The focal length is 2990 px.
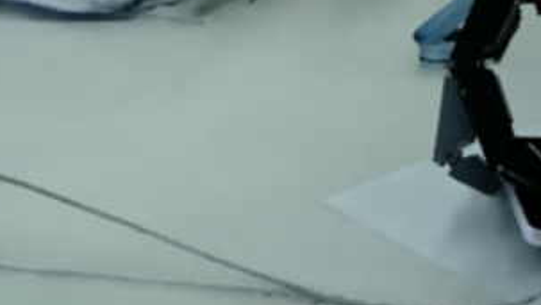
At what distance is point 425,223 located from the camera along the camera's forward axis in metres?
2.127

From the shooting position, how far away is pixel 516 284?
2.038 metres

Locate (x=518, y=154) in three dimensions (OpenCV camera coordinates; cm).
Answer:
(16.6, 0.1, 200.5)

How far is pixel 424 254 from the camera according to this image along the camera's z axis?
208.4 centimetres

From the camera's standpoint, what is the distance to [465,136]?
208.4 centimetres

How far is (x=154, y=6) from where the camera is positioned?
8.235 feet

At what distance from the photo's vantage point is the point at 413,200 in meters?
2.160

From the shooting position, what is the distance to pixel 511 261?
6.791 feet

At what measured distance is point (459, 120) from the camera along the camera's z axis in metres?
2.086

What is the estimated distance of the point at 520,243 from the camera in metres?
2.094

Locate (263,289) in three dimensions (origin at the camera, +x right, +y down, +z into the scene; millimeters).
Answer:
(-5, 94, 2036)

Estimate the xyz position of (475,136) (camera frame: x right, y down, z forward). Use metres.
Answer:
(0.144, -0.011, 2.108)
